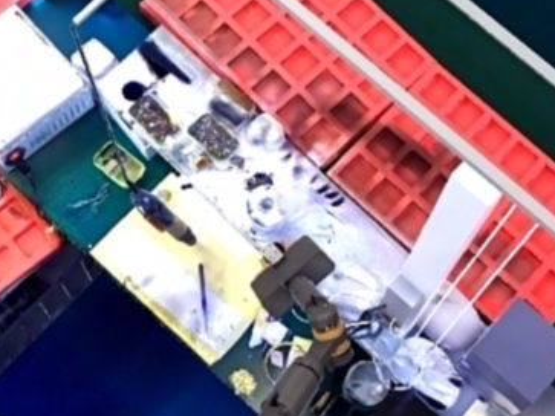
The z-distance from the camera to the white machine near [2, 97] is 2.24 meters.
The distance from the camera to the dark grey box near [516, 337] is 1.97 meters.
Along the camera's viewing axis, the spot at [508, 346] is 1.97 meters out.
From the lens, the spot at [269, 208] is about 2.22 meters away.
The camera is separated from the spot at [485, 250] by 2.26 meters.
